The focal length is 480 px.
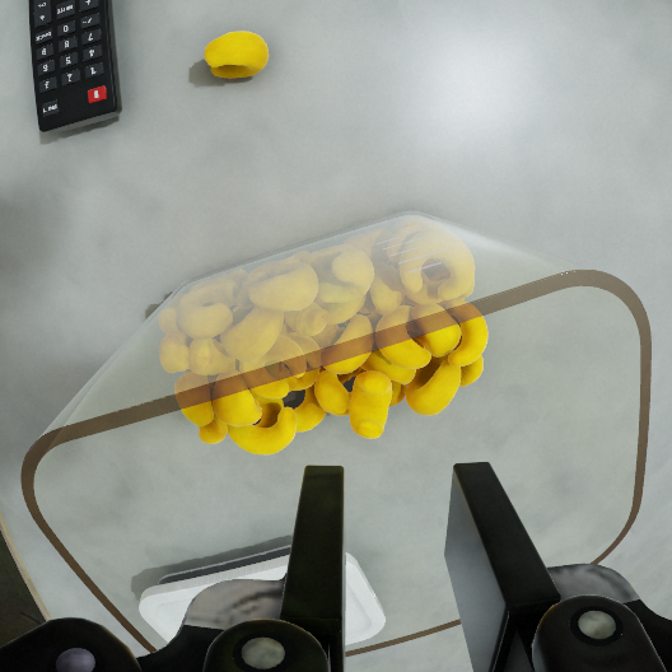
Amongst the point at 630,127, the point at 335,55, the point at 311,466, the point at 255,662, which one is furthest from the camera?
the point at 630,127

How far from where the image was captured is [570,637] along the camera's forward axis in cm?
3.7

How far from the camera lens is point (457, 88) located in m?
0.21

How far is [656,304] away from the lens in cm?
26.6

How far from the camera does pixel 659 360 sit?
28.3 cm

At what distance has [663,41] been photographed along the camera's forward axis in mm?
204

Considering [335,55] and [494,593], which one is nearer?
[494,593]

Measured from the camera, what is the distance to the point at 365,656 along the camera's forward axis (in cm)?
36.6

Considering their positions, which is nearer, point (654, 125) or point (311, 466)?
point (311, 466)

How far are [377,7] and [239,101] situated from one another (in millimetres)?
81

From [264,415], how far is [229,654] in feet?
0.69

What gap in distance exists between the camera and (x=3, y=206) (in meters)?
0.21

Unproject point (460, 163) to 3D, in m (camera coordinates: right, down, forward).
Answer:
(0.062, -0.086, 0.225)

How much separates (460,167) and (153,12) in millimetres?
173

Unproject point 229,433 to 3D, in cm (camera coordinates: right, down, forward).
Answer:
(-5.2, 4.8, 22.9)

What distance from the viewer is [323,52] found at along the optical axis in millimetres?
200

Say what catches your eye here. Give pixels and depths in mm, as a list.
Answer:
- puff (362,402): 227 mm

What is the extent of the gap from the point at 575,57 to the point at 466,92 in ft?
0.23
